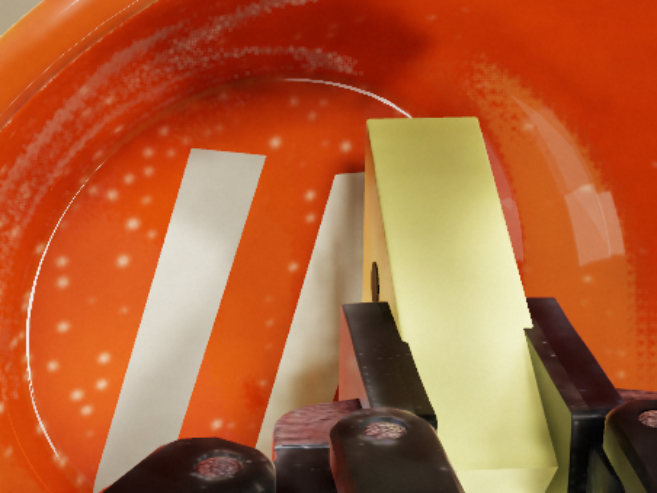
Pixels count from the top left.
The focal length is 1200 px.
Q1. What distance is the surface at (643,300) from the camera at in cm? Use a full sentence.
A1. The distance from the camera to the surface at (643,300) is 21.8 cm.

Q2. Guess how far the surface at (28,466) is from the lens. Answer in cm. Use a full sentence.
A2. Seen from the camera, the surface at (28,466) lies at a depth of 19.9 cm.

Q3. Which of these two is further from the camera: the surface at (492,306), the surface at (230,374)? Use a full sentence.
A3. Of the surface at (492,306) and the surface at (230,374), the camera is farther from the surface at (230,374).

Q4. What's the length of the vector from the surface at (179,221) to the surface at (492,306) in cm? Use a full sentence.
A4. The distance from the surface at (179,221) to the surface at (492,306) is 6.1 cm.

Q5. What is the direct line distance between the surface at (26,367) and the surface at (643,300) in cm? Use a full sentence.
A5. Taking depth into account, the surface at (26,367) and the surface at (643,300) are 10.9 cm apart.

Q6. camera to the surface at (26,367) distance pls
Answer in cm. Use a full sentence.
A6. The surface at (26,367) is at a depth of 19.7 cm.

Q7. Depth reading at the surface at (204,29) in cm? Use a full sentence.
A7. Along the camera's viewing axis, the surface at (204,29) is 17.9 cm out.

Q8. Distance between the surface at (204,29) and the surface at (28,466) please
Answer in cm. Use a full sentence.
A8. The surface at (204,29) and the surface at (28,466) are 7.8 cm apart.

